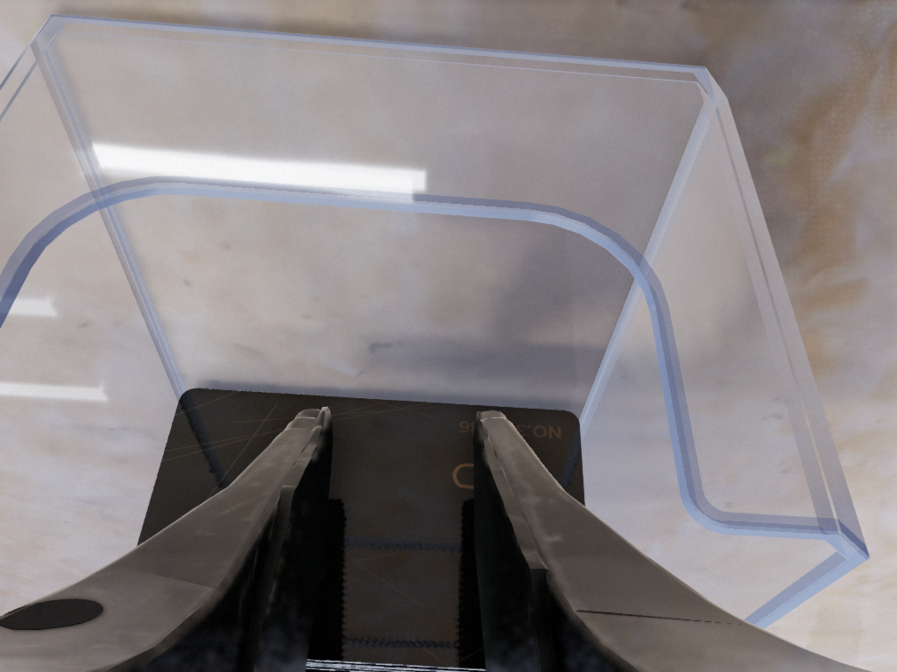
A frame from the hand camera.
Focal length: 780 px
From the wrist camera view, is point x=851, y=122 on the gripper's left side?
no

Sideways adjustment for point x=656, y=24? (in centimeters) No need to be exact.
3 centimeters to the right

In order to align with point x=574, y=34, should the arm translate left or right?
right

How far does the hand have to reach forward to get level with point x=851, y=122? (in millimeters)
about 15 millimeters

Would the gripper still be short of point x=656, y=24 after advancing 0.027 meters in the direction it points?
no

